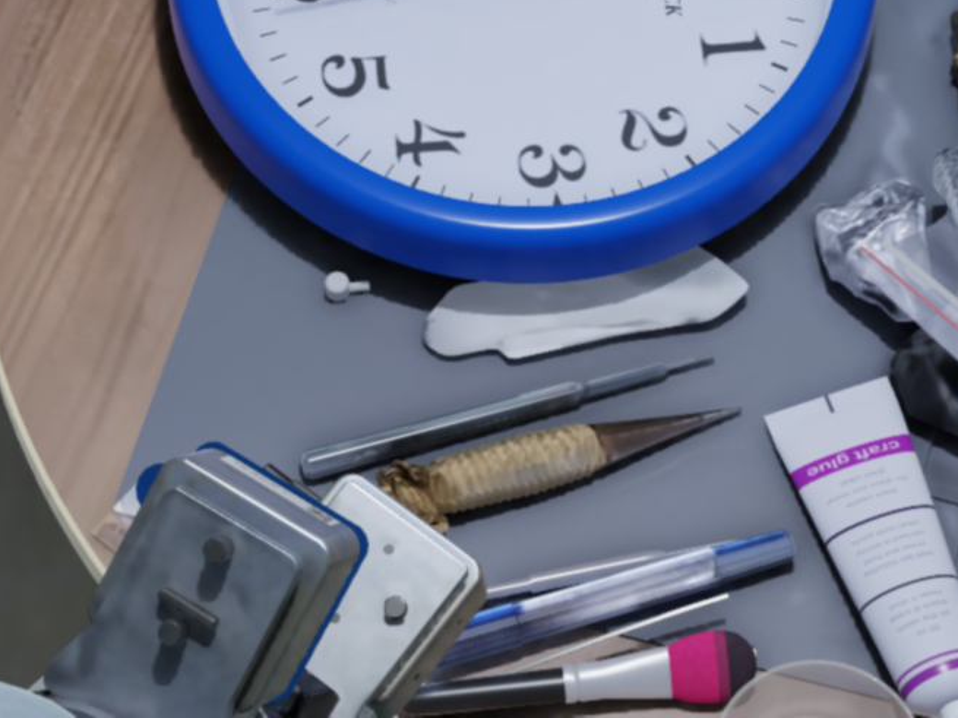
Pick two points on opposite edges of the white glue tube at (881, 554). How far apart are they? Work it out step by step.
Real size ≈ 3.6 cm
Opposite edges: (839, 572), (941, 531)
Apparent size = √((941 − 839)² + (572 − 531)²) = 110 px
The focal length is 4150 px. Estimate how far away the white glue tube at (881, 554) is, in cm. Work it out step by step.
Depth = focal length × real size / apparent size = 4150 × 3.6 / 110 = 135.8 cm
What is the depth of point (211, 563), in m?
0.85
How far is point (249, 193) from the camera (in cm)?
142.3
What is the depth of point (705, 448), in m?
1.39
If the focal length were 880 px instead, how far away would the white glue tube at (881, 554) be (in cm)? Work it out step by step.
Depth = focal length × real size / apparent size = 880 × 3.6 / 110 = 28.8 cm
